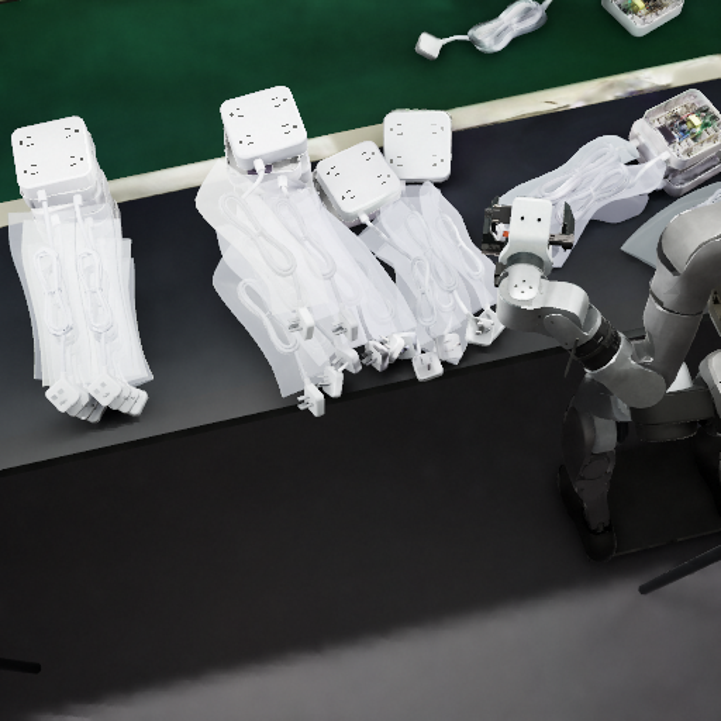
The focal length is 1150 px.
Q1. What depth does the camera see point (700, 285) at?
A1. 4.3 feet.

Q2. Where along the depth axis is point (235, 649), counting from the camera?
A2. 7.2 feet.

Q3. Which is more close to camera, point (485, 107) or point (378, 452)?
A3. Point (485, 107).

